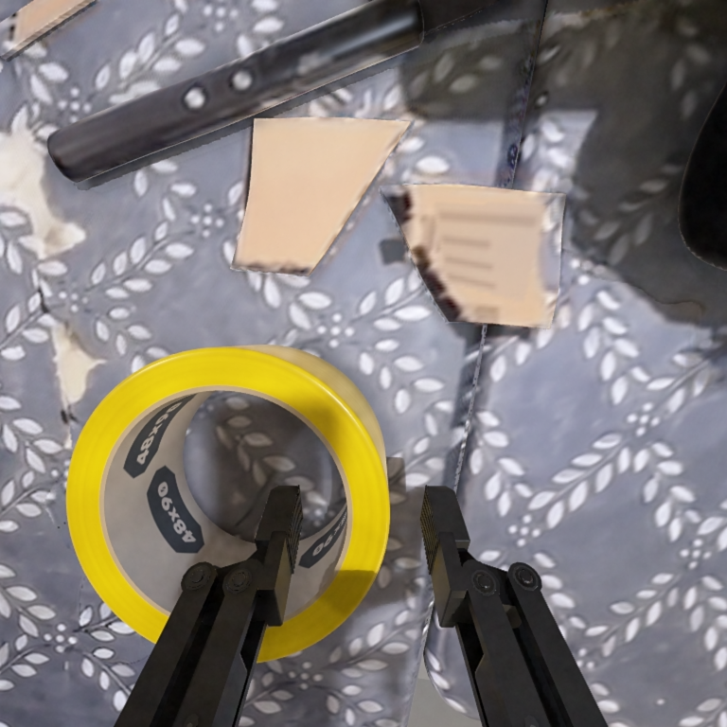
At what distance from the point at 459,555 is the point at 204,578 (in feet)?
0.205

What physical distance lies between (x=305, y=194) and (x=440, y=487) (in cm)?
12.5

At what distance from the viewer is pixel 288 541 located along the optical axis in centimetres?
8.8

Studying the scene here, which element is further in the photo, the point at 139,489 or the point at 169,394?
the point at 139,489

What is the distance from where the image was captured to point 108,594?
0.364 ft

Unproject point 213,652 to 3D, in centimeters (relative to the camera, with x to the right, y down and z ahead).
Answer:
(-3.0, 5.7, 6.6)

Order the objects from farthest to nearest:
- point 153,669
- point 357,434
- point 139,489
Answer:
point 139,489
point 357,434
point 153,669

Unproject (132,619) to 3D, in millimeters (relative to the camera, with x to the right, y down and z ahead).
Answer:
(-78, 86, 111)

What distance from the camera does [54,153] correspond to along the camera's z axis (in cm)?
13.3

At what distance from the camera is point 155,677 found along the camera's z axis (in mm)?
63

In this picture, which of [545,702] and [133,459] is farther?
[133,459]

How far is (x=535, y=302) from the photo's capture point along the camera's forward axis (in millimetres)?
140

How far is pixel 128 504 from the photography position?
0.119 meters

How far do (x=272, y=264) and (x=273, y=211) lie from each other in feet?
0.072

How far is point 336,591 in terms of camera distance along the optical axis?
10.8cm

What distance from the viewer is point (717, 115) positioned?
0.394ft
